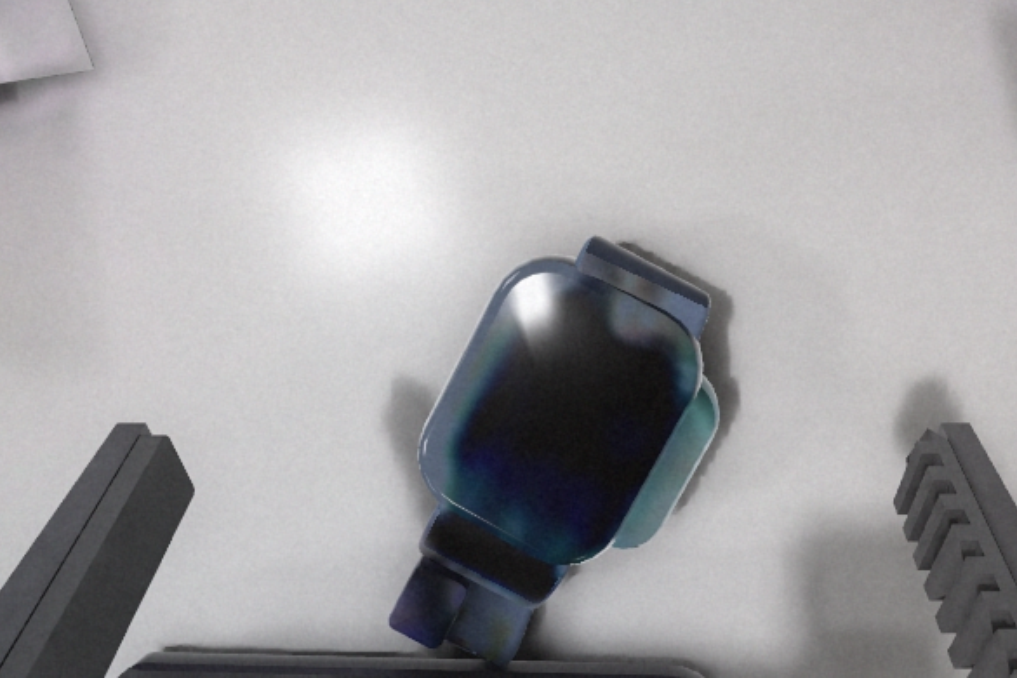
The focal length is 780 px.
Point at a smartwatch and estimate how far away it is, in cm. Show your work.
Pixel: (619, 414)
Edges: (436, 401), (667, 520)
Apparent size = √((667 − 436)² + (520 − 401)²) = 260 px
True size ≈ 4.4 cm
Depth = focal length × true size / apparent size = 780 × 4.4 / 260 = 13.2 cm
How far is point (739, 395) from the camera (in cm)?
15.3
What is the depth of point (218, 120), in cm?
15.1
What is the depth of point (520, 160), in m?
0.151
